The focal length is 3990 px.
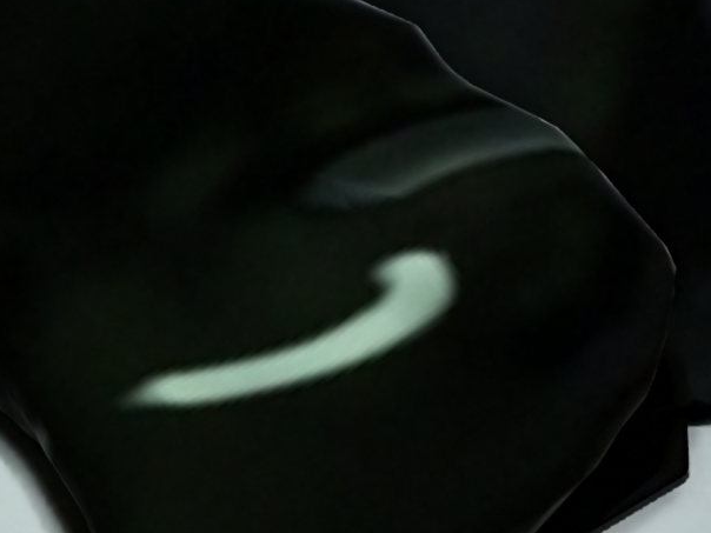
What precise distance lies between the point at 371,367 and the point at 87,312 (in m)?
0.036

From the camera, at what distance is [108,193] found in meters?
0.503

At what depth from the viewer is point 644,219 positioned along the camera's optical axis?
0.525 meters

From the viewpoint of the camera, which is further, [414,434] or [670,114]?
[670,114]

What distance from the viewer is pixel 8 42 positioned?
52.0cm

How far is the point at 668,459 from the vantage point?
51.1cm

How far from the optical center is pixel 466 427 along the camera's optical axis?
1.598 feet

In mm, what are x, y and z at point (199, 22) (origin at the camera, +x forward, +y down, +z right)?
(510, -31, -20)

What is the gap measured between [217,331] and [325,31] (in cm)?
4.3

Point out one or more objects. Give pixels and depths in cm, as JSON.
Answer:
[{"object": "glossy black fabric", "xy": [397, 355], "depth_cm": 48.8}]

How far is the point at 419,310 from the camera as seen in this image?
1.605ft

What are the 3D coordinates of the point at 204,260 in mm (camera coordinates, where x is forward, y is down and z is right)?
(496, -1, -19)

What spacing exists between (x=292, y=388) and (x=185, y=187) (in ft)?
0.101

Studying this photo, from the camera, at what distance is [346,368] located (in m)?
0.489

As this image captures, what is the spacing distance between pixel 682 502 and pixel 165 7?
9.2 centimetres

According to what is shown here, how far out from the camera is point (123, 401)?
0.489 m

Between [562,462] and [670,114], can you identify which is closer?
[562,462]
